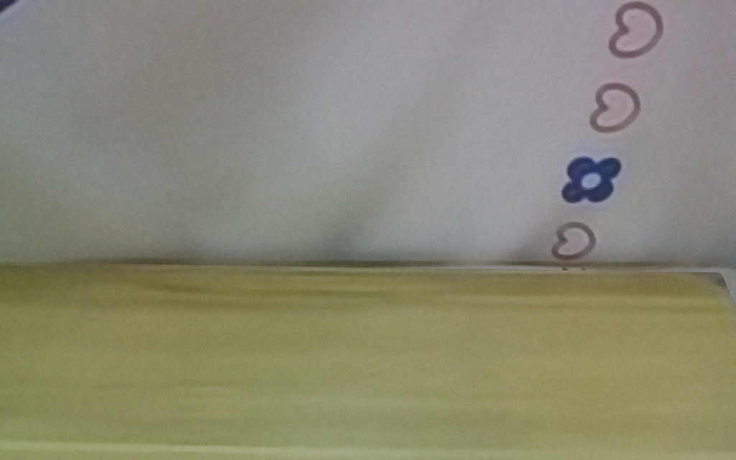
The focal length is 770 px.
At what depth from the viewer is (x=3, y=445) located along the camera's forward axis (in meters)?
0.377

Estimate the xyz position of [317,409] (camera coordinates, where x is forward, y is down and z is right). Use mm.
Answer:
(392, 91, -26)

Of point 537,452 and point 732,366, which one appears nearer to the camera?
point 537,452

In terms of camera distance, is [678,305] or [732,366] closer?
[732,366]

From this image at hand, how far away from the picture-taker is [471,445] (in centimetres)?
37.6

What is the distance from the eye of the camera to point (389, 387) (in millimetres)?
402

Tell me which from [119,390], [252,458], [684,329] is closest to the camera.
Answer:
[252,458]

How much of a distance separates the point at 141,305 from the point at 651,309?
0.293 m

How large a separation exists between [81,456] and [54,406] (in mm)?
36

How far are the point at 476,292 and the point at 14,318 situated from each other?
265mm

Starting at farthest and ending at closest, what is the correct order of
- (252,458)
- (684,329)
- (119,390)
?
(684,329) > (119,390) > (252,458)

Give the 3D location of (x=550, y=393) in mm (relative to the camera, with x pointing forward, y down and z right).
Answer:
(398, 84, 94)

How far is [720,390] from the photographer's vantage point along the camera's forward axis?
39.9 centimetres

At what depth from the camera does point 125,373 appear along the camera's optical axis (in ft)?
1.342

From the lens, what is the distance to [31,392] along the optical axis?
0.400 m

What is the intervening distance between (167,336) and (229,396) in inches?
2.24

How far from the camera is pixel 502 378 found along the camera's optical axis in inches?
15.96

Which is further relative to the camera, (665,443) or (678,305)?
(678,305)

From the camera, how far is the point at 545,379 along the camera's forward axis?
40.5 cm

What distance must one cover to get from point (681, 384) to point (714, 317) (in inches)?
2.22

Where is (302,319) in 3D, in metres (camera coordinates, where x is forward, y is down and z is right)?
(0.436, 0.051, -0.037)

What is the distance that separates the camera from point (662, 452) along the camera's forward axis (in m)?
0.373

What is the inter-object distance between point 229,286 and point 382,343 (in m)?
0.100
